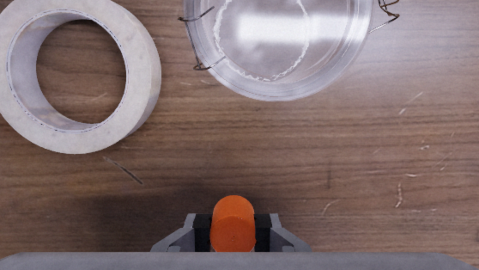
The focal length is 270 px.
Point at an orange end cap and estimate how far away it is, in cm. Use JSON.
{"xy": [229, 234], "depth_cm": 15.0}
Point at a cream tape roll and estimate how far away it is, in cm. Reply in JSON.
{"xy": [21, 80], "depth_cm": 19.3}
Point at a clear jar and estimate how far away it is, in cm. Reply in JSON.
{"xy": [309, 14], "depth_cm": 11.3}
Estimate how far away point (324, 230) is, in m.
0.224
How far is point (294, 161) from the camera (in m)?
0.216
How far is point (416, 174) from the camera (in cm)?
21.7
